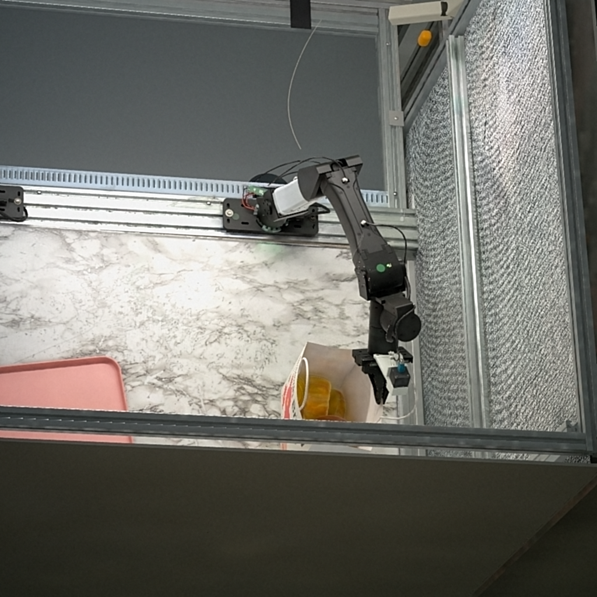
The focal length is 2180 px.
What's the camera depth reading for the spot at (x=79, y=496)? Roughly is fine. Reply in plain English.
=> I'd estimate 3.5 metres.
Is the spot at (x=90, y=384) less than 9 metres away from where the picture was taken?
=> yes
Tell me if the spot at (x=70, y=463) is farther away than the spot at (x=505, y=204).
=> no
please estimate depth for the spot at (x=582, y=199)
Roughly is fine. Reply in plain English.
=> Around 3.6 metres.
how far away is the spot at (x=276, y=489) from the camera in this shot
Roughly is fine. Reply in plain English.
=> The camera is 3.5 metres from the spot at (x=276, y=489).
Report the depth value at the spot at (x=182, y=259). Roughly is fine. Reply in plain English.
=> Its depth is about 4.4 metres.
